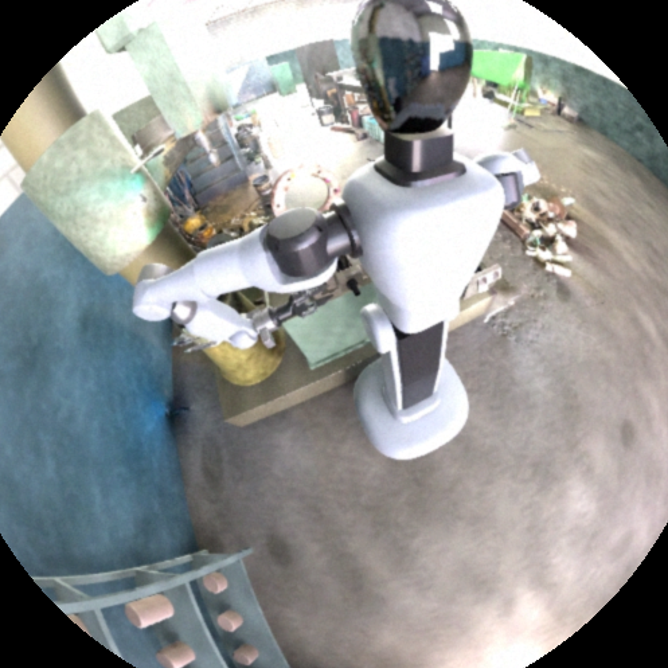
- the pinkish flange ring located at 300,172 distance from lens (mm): 794
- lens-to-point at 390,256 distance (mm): 359
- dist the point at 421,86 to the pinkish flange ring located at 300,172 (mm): 702
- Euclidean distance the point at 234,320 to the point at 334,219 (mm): 440
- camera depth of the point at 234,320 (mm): 698
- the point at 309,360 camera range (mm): 1426
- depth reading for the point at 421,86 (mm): 188
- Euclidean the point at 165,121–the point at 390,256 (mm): 1279
